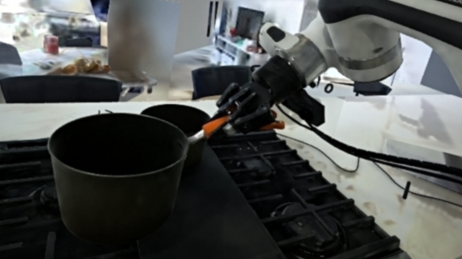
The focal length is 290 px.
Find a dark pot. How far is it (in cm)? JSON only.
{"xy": [144, 159], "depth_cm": 54.0}
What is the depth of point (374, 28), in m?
0.395
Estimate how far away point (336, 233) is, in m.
0.630
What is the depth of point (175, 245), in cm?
50.0
